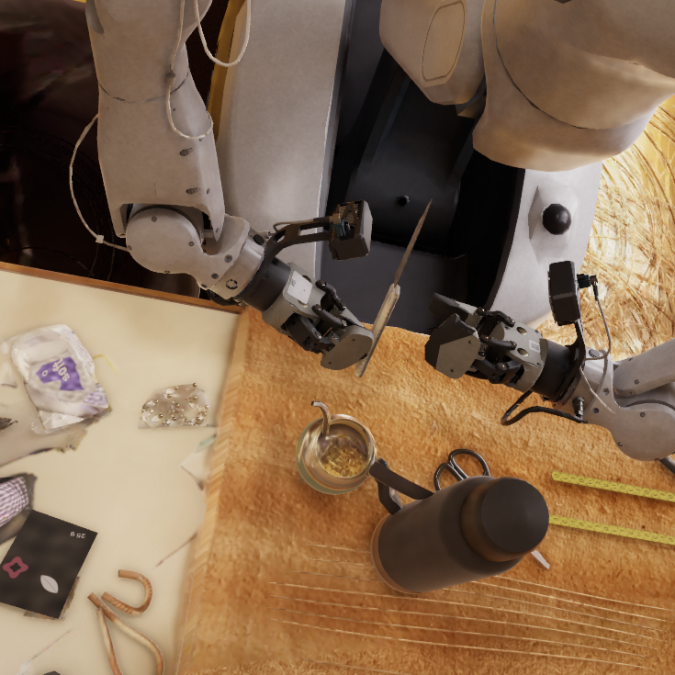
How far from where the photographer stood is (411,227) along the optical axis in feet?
7.23

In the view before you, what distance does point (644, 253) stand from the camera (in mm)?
2575

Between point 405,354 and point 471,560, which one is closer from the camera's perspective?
point 471,560

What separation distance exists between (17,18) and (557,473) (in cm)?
103.8

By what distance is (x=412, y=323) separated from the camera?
2.16 m

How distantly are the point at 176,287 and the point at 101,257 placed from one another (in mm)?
342

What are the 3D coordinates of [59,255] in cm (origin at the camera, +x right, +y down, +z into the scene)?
(-44.9, -13.2, 226.7)

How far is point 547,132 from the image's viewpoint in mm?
1544

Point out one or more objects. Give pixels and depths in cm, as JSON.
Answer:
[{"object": "green mate cup", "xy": [353, 447], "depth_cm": 147.4}, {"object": "knife", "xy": [376, 330], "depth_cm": 146.0}, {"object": "black thermos flask", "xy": [406, 551], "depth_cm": 141.1}, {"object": "black handled scissors", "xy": [458, 476], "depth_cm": 156.8}, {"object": "white purple tissue pack", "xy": [66, 361], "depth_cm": 148.3}]

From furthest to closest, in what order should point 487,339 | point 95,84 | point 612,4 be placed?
point 95,84
point 487,339
point 612,4

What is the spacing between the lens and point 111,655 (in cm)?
142.4

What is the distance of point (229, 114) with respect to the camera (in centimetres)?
206.6

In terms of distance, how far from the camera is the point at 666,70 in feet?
4.02

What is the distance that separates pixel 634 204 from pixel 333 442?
4.276 feet

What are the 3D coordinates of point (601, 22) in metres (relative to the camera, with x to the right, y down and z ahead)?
(0.227, -0.271, 1.209)

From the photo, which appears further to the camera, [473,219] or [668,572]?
[473,219]

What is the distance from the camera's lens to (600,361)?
1461mm

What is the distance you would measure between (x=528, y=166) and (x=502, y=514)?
567 millimetres
